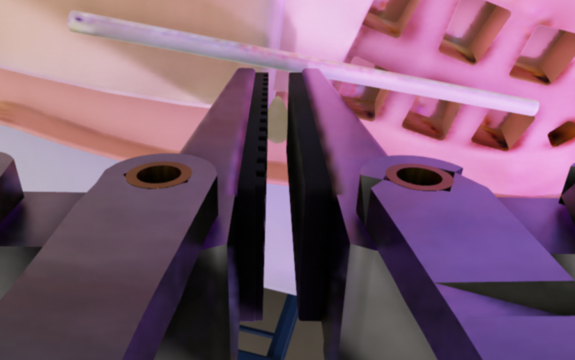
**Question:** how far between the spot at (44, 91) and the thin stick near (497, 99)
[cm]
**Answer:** Just about 14.1cm.

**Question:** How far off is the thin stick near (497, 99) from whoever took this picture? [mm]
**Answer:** Around 120mm.

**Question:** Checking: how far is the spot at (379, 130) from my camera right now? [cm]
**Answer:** Looks like 13.5cm.

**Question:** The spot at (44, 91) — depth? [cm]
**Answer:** Looks like 15.5cm.

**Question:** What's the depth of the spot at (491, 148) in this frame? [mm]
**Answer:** Maybe 133mm.

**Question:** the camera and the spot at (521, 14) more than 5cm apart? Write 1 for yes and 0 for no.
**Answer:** 1

